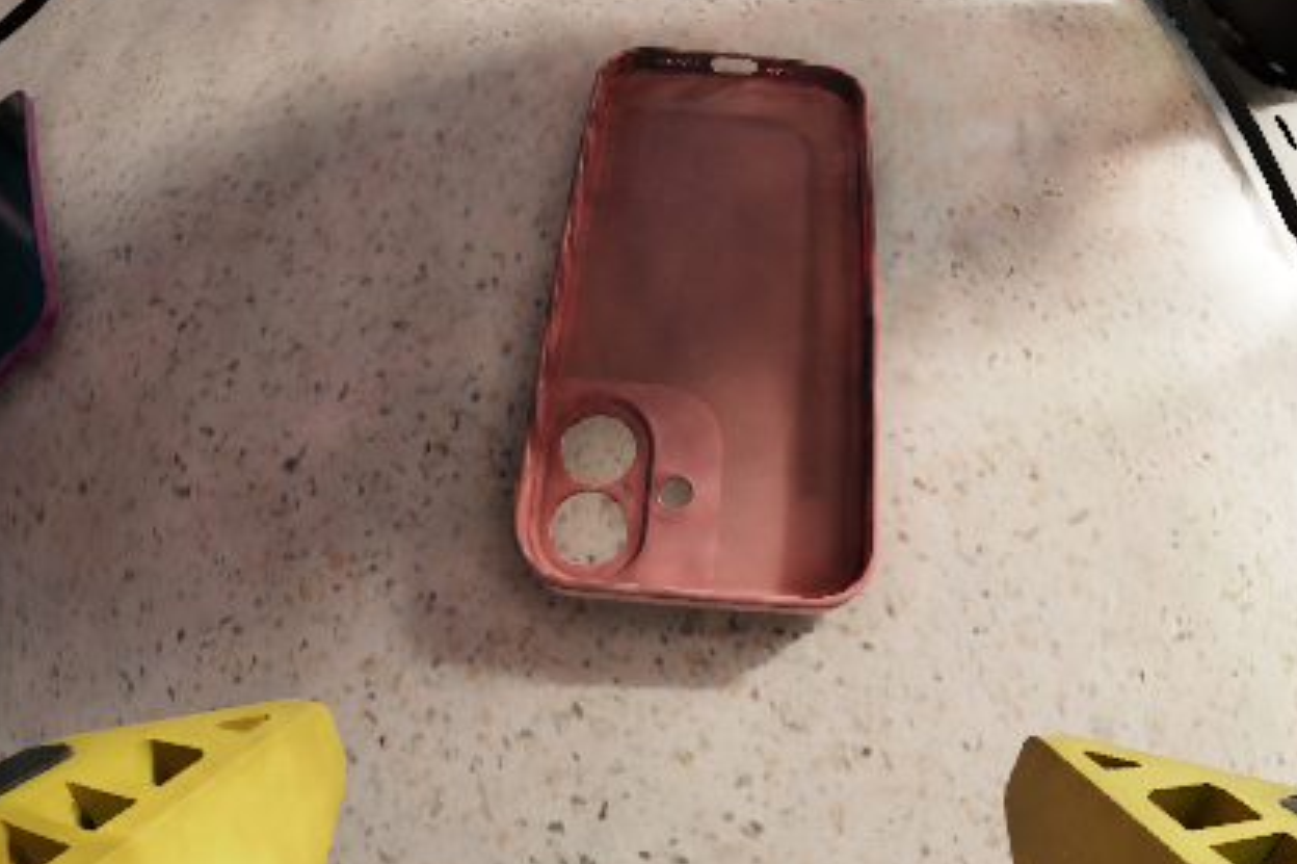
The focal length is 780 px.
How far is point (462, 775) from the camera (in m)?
0.146
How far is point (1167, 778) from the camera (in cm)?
7.5
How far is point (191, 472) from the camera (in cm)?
16.0
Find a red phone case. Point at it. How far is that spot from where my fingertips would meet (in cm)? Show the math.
Where the fingertips would meet: pixel (674, 770), depth ~ 9.6 cm
Red phone case: pixel (724, 329), depth ~ 17.4 cm
Ahead = object depth - fingertip depth = 17.4 - 9.6 = 7.8 cm
Right of the fingertips ~ 0.8 cm
Down from the fingertips ~ -7.4 cm
Distance = sqrt(ahead**2 + right**2 + down**2) = sqrt(7.8**2 + 0.8**2 + (-7.4)**2) = 10.8 cm
